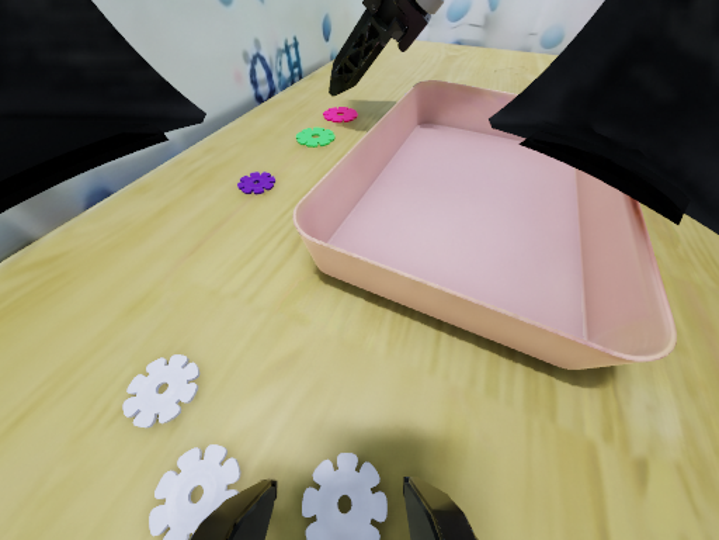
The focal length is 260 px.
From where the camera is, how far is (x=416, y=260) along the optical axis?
0.175 meters

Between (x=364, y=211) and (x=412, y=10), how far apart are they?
174mm

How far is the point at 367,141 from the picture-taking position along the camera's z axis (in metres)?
0.203

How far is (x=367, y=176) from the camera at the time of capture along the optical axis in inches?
8.51

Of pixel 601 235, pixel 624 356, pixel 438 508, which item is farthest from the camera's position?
pixel 601 235

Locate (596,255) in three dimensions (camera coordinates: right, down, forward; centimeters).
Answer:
(14.9, -0.9, 16.6)

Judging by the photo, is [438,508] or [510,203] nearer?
[438,508]

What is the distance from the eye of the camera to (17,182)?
0.011m

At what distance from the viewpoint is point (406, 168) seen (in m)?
0.245

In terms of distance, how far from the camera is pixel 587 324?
0.146 metres

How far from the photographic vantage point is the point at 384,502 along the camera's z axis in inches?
3.93

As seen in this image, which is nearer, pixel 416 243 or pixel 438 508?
pixel 438 508

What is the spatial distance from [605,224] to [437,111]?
20.5cm

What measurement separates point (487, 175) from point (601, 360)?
18.1 cm

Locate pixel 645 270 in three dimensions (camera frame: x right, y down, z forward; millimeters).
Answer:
(140, 0, 130)

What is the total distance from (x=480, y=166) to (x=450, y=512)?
26.0 centimetres

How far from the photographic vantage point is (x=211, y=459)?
108 mm
